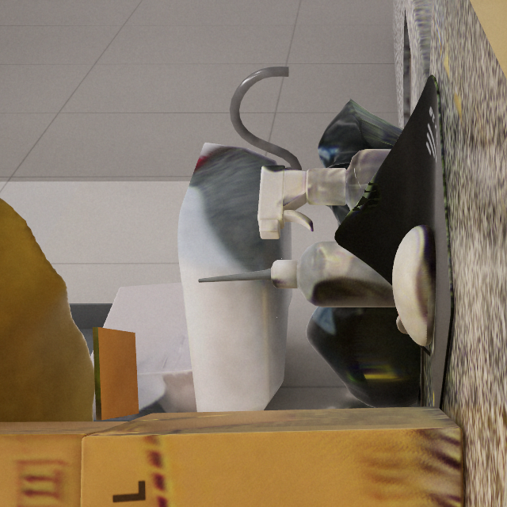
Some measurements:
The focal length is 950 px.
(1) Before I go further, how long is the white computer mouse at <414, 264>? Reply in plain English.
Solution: Physically, the white computer mouse at <414, 264> is about 8.6 cm in length.
